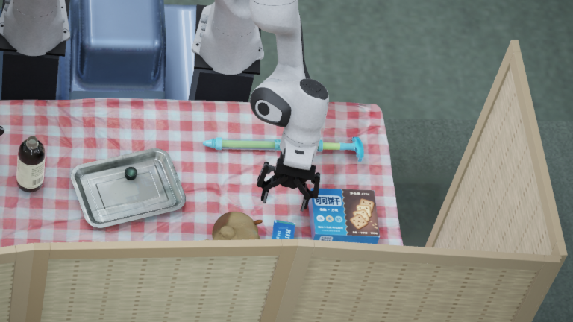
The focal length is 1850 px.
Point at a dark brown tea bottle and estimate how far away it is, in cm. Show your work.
Pixel: (32, 162)
Endpoints: (17, 163), (44, 165)
Apparent size = sqrt((44 - 17)**2 + (165 - 163)**2) = 27 px
Real size ~ 6.4 cm
Distance from the camera = focal length * real size / apparent size = 1850 * 6.4 / 27 = 438.5 cm
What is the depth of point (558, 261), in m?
3.432
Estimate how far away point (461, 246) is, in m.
4.100
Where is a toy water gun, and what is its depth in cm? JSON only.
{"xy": [223, 144], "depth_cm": 459.4}
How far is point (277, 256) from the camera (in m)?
3.406
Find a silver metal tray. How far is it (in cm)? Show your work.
Pixel: (98, 197)
Endpoints: (78, 199), (177, 175)
Apparent size = sqrt((177 - 78)**2 + (199 - 175)**2) = 102 px
Real size ~ 25.2 cm
Distance from the camera = focal length * real size / apparent size = 1850 * 25.2 / 102 = 457.1 cm
